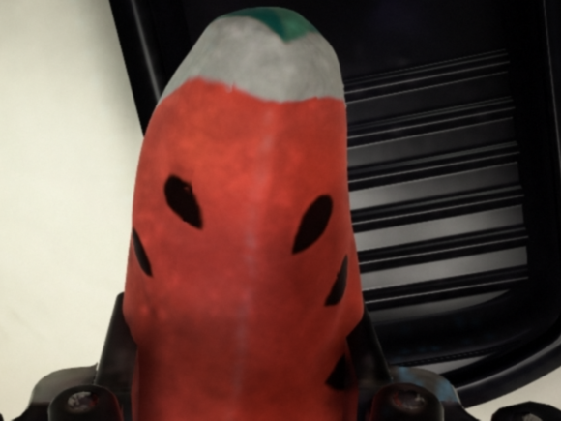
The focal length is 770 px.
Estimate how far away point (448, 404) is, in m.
0.138
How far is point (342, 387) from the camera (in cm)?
15.4
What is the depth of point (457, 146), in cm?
29.2
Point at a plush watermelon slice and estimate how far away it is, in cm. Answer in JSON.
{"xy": [224, 210], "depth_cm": 12.4}
